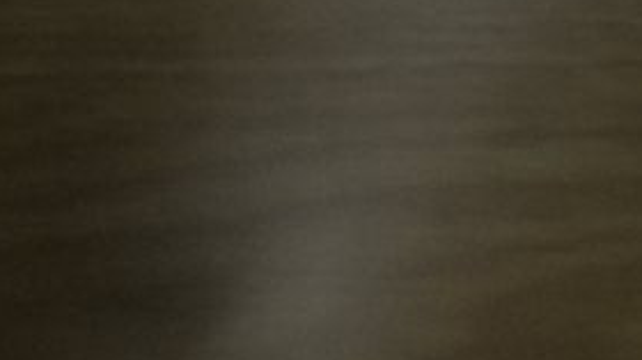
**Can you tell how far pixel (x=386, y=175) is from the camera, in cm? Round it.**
19 centimeters

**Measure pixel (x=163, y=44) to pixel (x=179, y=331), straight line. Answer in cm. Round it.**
5 centimeters

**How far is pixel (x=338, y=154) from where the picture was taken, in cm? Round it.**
19 centimeters

